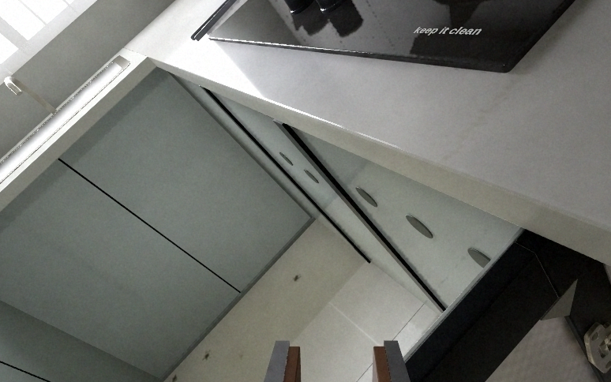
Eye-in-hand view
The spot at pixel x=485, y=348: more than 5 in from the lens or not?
yes
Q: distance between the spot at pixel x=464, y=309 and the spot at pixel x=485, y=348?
1.1 in
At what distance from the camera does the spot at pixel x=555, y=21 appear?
10.7 in
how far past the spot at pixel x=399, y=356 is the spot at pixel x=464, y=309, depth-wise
4.7 in
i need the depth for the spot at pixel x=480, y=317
8.8 in
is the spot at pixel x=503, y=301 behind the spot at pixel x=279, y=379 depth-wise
yes
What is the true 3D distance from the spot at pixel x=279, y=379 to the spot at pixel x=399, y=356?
1.2 in
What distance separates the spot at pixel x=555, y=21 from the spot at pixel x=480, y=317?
7.7 in
